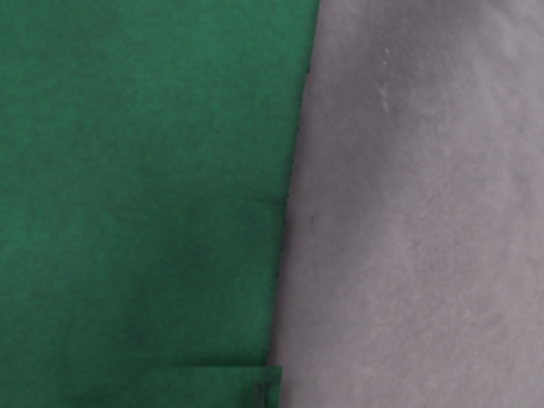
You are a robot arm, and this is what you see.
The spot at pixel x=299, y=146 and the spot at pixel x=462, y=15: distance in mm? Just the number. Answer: 122
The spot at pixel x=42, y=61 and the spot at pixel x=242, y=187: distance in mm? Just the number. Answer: 91
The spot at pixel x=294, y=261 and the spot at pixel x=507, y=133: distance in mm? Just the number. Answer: 150
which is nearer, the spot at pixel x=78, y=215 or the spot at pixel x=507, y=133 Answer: spot at pixel x=78, y=215
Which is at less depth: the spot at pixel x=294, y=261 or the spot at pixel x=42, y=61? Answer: spot at pixel x=42, y=61
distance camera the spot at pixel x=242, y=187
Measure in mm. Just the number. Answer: 220
